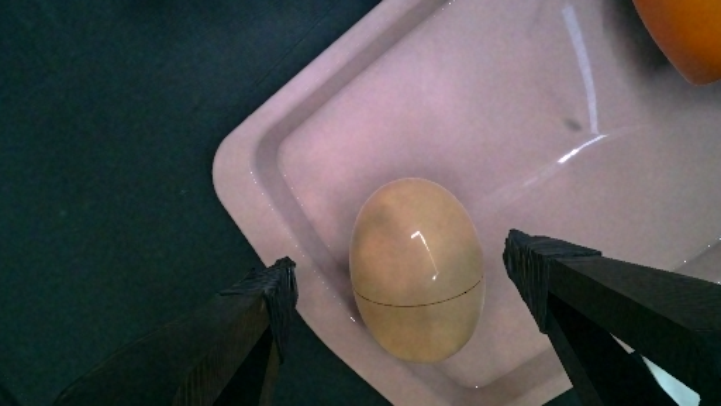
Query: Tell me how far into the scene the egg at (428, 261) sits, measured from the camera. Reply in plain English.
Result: It's roughly 5.3 in from the lens.
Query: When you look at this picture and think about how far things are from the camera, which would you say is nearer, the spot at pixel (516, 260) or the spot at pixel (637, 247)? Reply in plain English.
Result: The spot at pixel (516, 260) is closer.
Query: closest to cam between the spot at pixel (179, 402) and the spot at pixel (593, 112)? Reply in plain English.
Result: The spot at pixel (179, 402), by the look of it.
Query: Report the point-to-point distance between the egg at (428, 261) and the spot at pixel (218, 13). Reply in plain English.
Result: I'd say 4.1 in.
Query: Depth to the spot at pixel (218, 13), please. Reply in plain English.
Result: Depth: 6.3 in.
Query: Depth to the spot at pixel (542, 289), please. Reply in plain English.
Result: Around 4.8 in.
